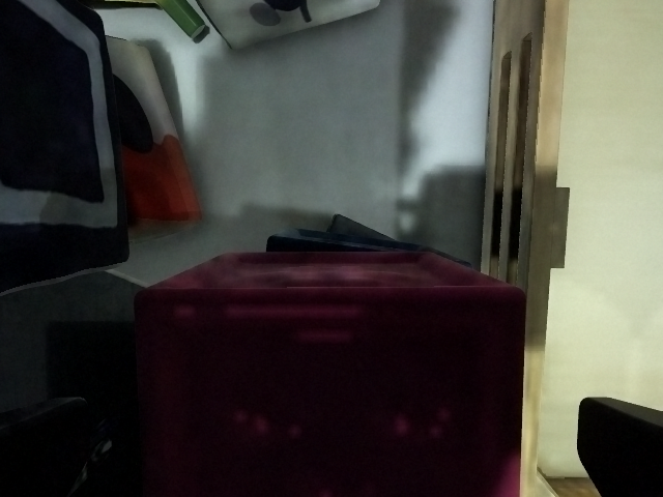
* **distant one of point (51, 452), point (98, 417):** Point (98, 417).
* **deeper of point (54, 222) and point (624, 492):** Point (54, 222).
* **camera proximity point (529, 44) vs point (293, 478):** Point (293, 478).
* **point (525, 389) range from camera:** 173 mm.
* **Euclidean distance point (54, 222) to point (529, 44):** 181 mm.
